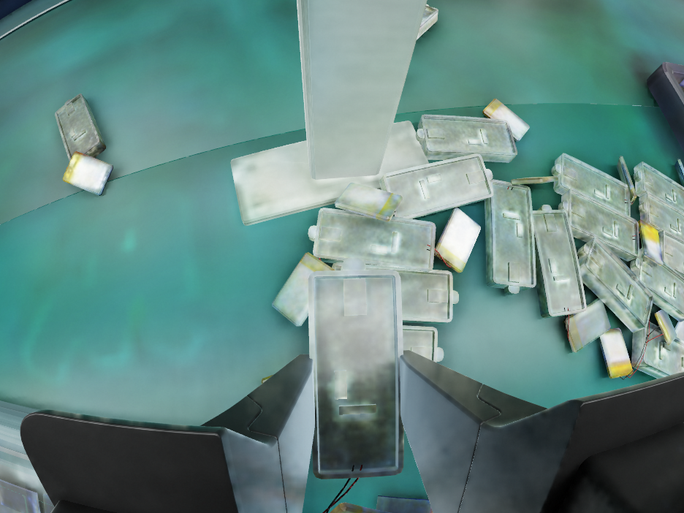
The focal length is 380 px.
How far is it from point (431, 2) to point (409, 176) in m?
0.184

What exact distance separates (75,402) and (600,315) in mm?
305

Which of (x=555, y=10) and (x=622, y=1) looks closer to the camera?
(x=555, y=10)

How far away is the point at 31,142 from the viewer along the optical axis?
21.0 centimetres

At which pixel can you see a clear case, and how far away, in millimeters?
[356,365], 101 millimeters

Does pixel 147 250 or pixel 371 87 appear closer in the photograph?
pixel 371 87

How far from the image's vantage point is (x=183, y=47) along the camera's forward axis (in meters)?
0.234

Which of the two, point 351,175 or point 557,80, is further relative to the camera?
point 557,80

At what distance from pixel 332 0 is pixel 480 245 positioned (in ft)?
0.487

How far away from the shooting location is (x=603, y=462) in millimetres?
34

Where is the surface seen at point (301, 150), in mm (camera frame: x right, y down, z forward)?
(-22, -59, 202)

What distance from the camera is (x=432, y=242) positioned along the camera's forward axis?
0.183 m

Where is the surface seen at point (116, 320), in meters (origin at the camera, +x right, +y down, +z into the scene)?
(-0.122, 0.033, 0.177)

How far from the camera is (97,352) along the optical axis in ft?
0.563

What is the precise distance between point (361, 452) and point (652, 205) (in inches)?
10.12

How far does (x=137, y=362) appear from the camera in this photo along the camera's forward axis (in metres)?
0.172

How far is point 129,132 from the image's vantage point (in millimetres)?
213

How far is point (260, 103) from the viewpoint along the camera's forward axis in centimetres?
22.0
